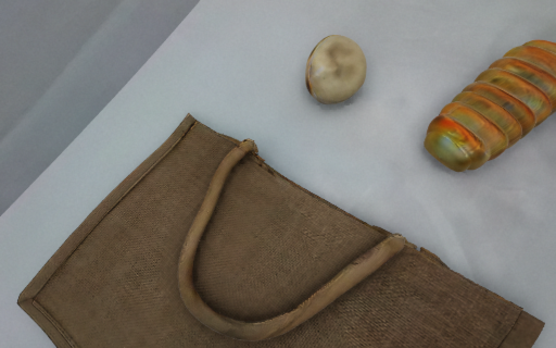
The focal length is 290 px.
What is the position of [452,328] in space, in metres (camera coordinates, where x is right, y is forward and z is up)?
(0.130, 0.215, -0.116)

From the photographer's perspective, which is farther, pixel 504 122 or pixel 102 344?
pixel 102 344

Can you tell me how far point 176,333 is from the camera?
0.273m

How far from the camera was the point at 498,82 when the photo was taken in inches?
9.93

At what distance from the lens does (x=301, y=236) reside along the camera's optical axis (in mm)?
269

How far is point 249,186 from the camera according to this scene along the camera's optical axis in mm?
299

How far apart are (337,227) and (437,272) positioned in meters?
0.085

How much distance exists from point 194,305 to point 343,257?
0.138 metres

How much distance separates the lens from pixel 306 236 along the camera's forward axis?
26.8cm

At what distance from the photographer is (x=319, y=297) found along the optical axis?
0.234 metres

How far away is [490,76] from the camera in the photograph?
0.849 ft

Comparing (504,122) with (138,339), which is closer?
(504,122)

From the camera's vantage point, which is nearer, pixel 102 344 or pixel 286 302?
pixel 286 302

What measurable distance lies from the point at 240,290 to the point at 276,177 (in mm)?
113

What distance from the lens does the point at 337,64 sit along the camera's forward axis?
296mm

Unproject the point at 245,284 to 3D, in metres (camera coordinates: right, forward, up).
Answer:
(-0.030, 0.270, -0.103)

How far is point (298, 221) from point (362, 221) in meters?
0.059

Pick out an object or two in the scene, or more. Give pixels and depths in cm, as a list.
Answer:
- long bread (481,117): 24.1 cm
